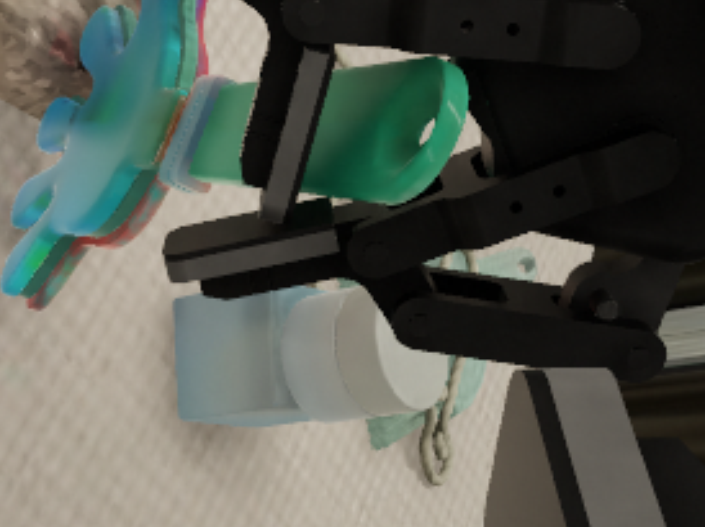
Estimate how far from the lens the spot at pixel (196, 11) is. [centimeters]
46.0 centimeters or so.
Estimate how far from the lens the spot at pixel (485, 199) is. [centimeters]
30.4 centimeters or so.
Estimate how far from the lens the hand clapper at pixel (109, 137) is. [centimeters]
44.3 centimeters or so.
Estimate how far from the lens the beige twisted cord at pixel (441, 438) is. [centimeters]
70.8 centimeters or so.
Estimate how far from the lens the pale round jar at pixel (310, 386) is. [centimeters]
54.6 centimeters or so.
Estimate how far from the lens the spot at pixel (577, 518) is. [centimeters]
9.9 centimeters or so.
